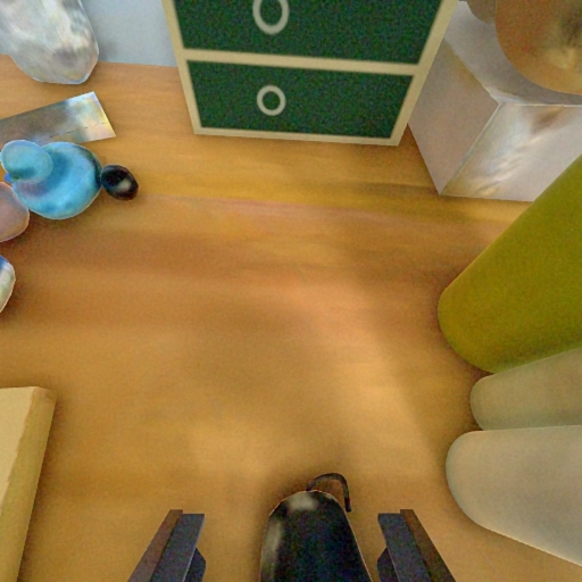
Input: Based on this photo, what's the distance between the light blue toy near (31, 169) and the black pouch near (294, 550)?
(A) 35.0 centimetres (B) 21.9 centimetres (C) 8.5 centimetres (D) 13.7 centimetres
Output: B
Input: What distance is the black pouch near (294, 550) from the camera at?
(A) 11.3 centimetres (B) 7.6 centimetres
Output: A
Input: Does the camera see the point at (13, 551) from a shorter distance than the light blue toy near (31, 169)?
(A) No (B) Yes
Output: B
